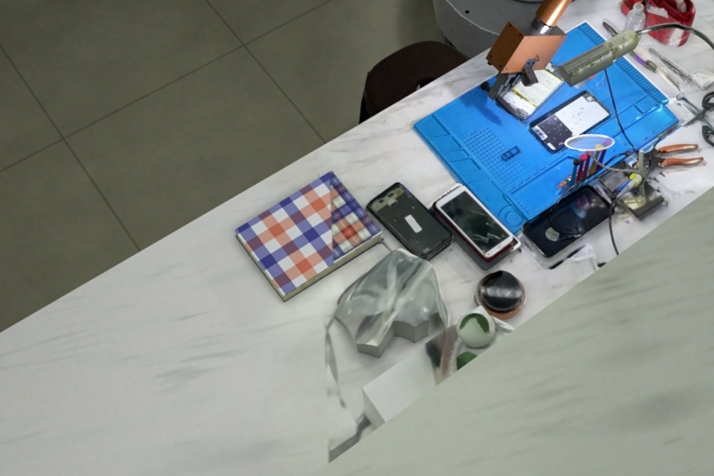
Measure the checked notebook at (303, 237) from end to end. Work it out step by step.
Real size ≈ 21.3 cm
Edges: (258, 267), (359, 203)
Size in the image = sqrt((359 - 258)^2 + (267 - 203)^2) = 120 px
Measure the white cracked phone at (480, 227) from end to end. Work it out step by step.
Real size ≈ 14.7 cm
Edges: (447, 193), (501, 249)
Size in the image = sqrt((501 - 447)^2 + (249 - 193)^2) = 78 px
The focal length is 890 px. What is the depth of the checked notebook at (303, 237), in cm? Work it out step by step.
Depth = focal length * real size / size in the image = 890 * 21.3 / 120 = 158.0 cm
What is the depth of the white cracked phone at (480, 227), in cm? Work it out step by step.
Depth = focal length * real size / size in the image = 890 * 14.7 / 78 = 167.7 cm
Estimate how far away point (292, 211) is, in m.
1.59
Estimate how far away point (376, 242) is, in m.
1.59
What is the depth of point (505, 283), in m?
1.49
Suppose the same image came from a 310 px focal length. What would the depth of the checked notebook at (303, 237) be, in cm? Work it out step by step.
Depth = focal length * real size / size in the image = 310 * 21.3 / 120 = 55.0 cm
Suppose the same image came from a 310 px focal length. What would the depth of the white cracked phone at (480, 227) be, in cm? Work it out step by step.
Depth = focal length * real size / size in the image = 310 * 14.7 / 78 = 58.4 cm
